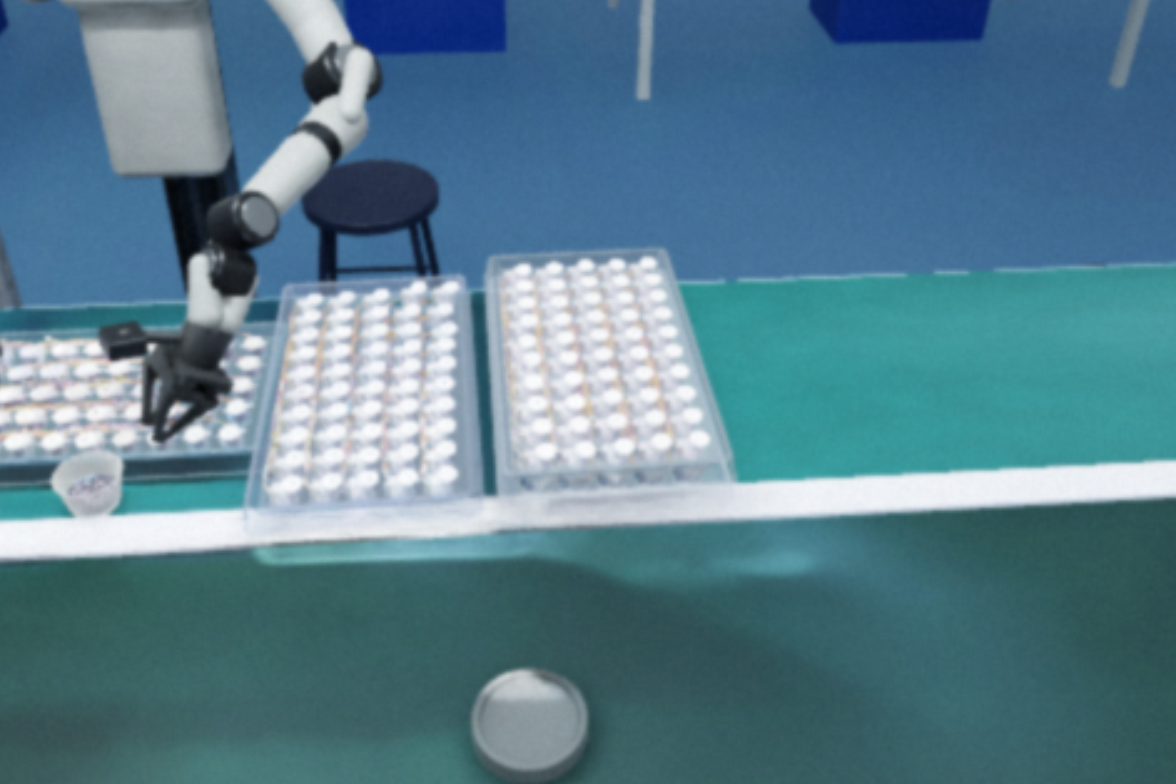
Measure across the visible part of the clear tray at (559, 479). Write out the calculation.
Physical span ≈ 25.6 cm
Edges: (490, 379), (702, 365)
Apparent span = √((702 − 490)² + (379 − 365)²) = 212 px
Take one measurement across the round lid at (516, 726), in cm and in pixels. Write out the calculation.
Physical span ≈ 10.2 cm
Edges: (471, 726), (587, 726)
Apparent span = 587 − 471 = 116 px
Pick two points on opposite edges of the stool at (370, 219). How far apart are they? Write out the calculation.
Physical span ≈ 25.2 cm
Edges: (311, 223), (431, 215)
Apparent span = √((431 − 311)² + (223 − 215)²) = 120 px
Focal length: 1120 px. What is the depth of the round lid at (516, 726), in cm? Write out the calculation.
Depth = focal length × physical span / apparent span = 1120 × 10.2 / 116 = 98.5 cm
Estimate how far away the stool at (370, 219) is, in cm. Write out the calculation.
Depth = focal length × physical span / apparent span = 1120 × 25.2 / 120 = 235.2 cm
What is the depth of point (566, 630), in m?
1.101
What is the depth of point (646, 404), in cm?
129.6
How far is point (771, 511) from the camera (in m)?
1.232
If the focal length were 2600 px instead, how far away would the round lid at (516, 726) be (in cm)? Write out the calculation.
Depth = focal length × physical span / apparent span = 2600 × 10.2 / 116 = 228.6 cm
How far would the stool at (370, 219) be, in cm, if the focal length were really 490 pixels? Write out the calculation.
Depth = focal length × physical span / apparent span = 490 × 25.2 / 120 = 102.9 cm
